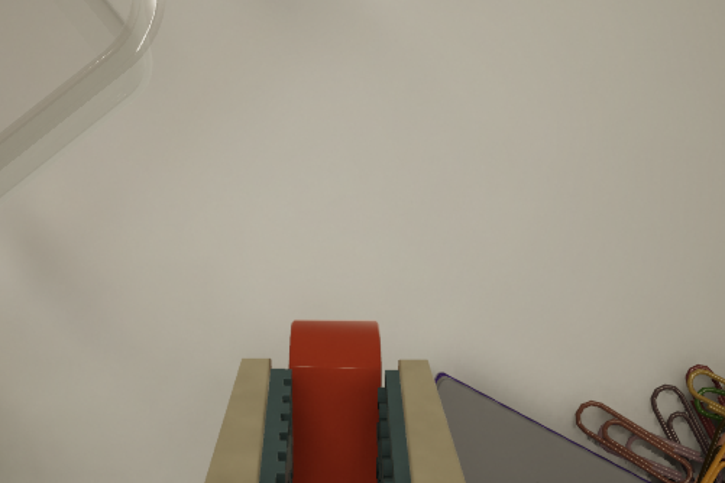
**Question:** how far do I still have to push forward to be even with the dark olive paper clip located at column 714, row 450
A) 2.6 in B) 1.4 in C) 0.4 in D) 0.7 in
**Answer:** A

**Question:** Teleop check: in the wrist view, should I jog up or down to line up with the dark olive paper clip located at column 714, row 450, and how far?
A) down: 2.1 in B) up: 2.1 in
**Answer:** A

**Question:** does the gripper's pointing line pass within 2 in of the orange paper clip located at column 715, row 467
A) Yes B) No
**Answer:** B

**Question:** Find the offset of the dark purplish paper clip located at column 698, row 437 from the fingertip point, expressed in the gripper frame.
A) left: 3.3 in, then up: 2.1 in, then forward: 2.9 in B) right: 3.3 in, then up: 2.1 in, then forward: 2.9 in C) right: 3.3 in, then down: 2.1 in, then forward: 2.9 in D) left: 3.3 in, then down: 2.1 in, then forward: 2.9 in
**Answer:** C

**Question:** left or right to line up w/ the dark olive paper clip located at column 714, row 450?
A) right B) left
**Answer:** A

